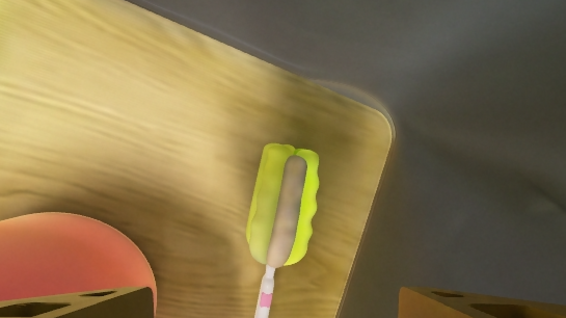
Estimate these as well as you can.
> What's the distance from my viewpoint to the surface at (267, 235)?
22.9cm
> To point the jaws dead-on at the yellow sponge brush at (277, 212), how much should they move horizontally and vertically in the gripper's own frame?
Left by 0.7cm / down by 2.1cm
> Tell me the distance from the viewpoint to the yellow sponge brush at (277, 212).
22.6cm
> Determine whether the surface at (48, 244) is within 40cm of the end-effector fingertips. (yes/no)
Yes
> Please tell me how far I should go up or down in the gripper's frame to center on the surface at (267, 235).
Down by 4.0cm
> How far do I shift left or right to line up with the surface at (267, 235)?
Left by 1.5cm
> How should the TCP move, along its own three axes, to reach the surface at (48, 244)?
Left by 13.4cm / down by 2.0cm / forward by 8.6cm
